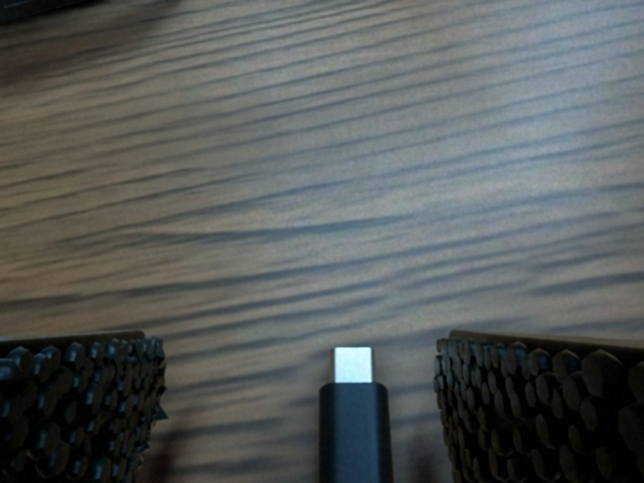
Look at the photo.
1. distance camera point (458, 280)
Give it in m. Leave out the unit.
0.117
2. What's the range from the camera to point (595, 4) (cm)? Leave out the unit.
18.3
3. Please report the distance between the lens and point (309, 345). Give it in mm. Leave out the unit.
109
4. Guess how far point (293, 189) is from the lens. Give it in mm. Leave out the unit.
135
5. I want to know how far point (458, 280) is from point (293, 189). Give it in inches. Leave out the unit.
1.7
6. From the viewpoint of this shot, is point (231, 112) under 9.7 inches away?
Yes.
